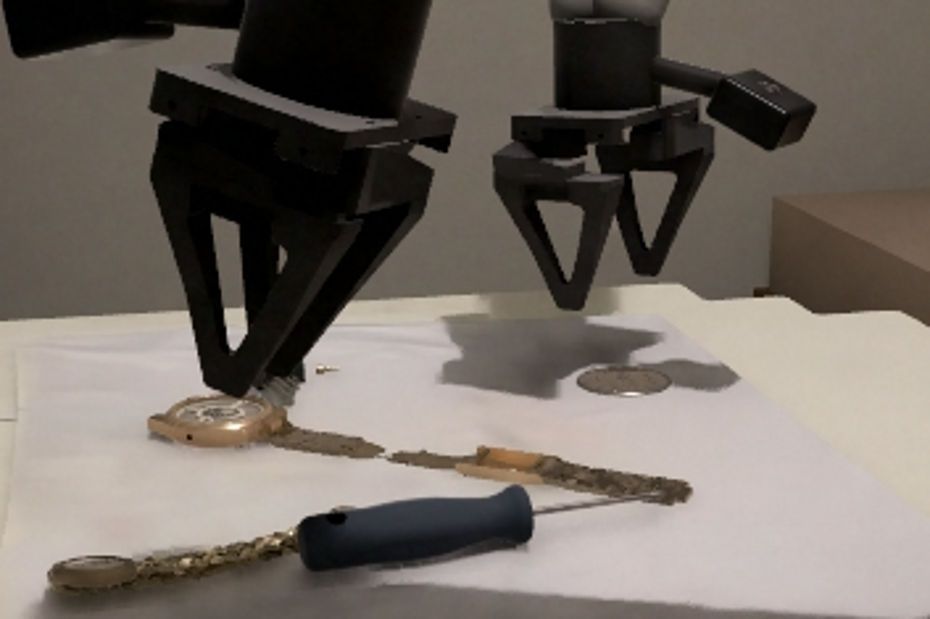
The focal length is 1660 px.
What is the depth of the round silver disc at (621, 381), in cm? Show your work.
Actual size: about 5.1 cm
Endpoints: (577, 381), (671, 381)
Apparent size = 671 - 577 = 94 px
Distance = focal length * actual size / apparent size = 1660 * 5.1 / 94 = 90.1 cm
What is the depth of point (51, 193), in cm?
271.5
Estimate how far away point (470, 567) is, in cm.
67.6
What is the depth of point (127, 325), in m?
1.063
